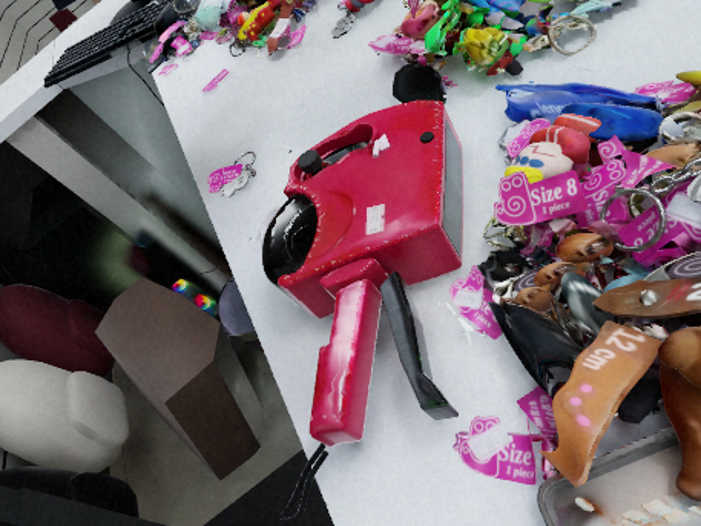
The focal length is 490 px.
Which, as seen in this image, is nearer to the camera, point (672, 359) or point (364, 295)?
point (672, 359)

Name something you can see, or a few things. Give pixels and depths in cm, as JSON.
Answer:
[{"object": "brown lettered key fob", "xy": [626, 302], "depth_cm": 22.1}, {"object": "orange key fob", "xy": [606, 368], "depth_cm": 21.7}, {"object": "red price labeller", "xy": [382, 174], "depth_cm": 32.7}]

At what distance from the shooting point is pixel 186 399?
128.7 cm

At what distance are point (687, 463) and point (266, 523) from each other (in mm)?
1140

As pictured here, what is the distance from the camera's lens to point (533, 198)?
0.907 feet

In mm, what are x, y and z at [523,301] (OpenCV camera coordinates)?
(84, 18, 253)

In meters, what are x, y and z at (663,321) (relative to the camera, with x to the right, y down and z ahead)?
(0.137, 0.025, 0.233)

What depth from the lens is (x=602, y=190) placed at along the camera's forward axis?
268 mm

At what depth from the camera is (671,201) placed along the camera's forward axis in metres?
0.234

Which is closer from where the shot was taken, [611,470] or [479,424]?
[611,470]

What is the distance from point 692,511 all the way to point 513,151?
0.210 m

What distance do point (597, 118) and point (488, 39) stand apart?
5.10 inches

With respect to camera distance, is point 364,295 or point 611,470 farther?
point 364,295

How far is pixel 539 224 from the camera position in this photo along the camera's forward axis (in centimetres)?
29.0

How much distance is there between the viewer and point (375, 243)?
297 mm

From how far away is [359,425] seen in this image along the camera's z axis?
0.272 metres

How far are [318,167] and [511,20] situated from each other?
19.2cm

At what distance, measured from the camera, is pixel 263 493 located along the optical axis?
3.985ft
